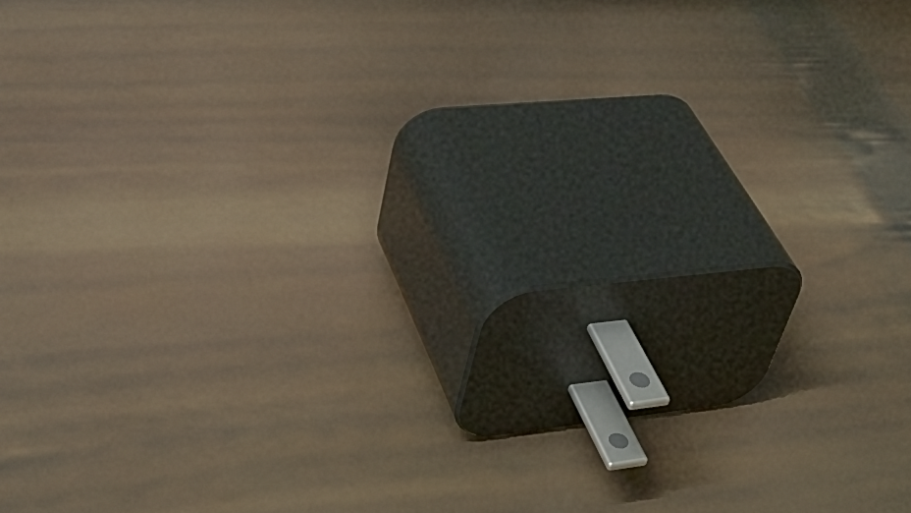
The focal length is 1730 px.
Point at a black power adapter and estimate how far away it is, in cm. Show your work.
Location: (521, 237)
Edge pixels: (429, 357), (725, 160)
Size in the image = √((725 - 429)² + (357 - 160)²) = 356 px
Real size ≈ 5.6 cm
Depth = focal length × real size / size in the image = 1730 × 5.6 / 356 = 27.2 cm
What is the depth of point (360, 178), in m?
0.302
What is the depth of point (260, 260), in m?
0.281
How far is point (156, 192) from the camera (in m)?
0.289
